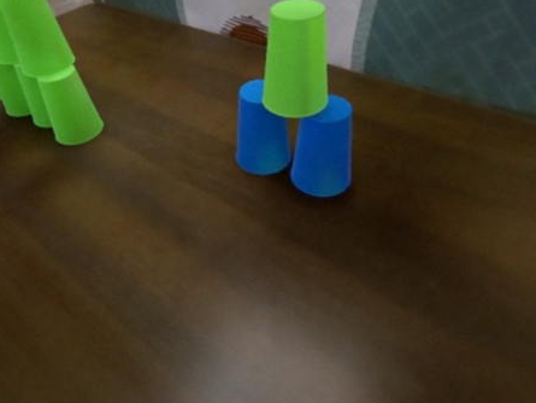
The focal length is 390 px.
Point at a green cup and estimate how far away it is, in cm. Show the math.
Pixel: (306, 31)
Opposite edges: (266, 58), (326, 58)
Size in the image = 326 − 266 = 60 px
Physical size ≈ 4.8 cm
Distance = focal length × physical size ÷ size in the image = 390 × 4.8 ÷ 60 = 31.2 cm
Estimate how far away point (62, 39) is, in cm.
43.4
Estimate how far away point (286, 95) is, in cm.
32.5
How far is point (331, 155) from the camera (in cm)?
34.6
